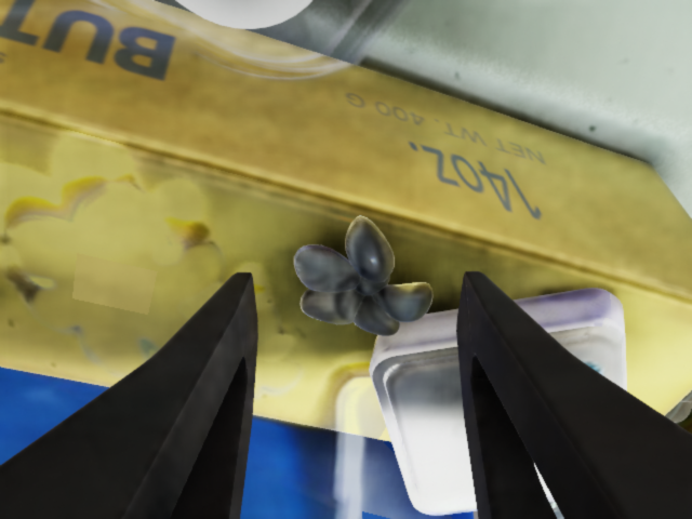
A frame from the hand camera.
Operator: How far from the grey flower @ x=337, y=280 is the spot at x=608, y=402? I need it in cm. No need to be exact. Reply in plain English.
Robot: Looks like 6 cm.
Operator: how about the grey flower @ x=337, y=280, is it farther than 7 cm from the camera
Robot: Yep
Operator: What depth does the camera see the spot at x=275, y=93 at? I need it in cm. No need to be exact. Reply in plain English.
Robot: About 14 cm.
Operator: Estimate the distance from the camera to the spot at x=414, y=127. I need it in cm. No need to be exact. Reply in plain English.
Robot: 15 cm from the camera.
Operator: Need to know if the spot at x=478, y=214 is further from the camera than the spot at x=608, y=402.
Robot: Yep
